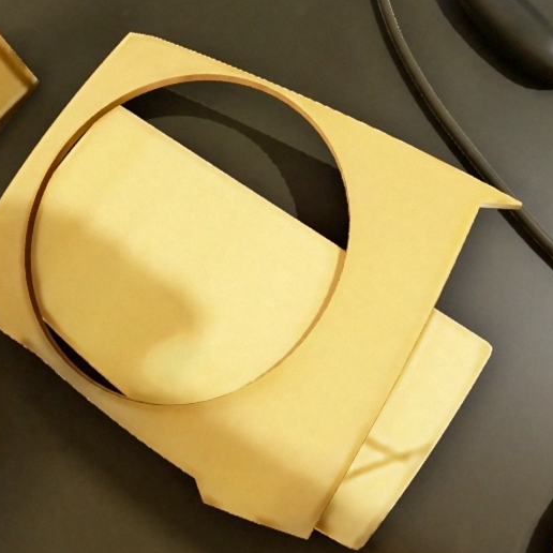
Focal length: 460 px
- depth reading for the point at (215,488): 9.4 cm.
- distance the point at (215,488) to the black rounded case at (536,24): 16.0 cm.
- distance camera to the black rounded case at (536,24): 11.4 cm.
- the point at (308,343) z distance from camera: 9.8 cm.
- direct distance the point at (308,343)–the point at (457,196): 4.9 cm.
